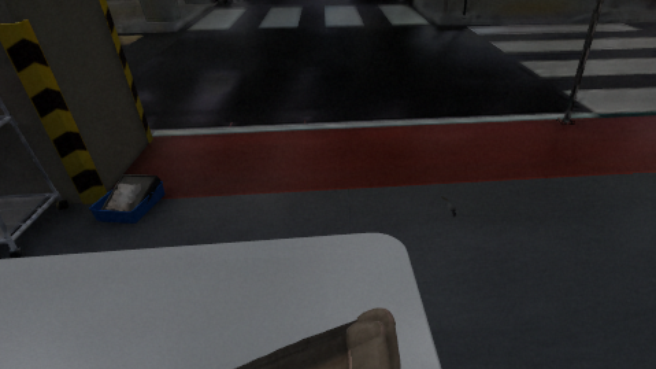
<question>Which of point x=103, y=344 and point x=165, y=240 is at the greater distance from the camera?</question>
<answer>point x=165, y=240</answer>
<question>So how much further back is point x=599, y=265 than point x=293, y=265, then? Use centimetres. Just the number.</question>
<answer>106.7</answer>
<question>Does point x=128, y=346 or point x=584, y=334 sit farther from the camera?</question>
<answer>point x=584, y=334</answer>
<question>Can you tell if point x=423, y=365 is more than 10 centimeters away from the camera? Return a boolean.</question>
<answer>true</answer>
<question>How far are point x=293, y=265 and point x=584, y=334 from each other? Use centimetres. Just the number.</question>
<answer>125.3</answer>
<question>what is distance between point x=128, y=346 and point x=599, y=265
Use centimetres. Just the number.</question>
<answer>170.9</answer>
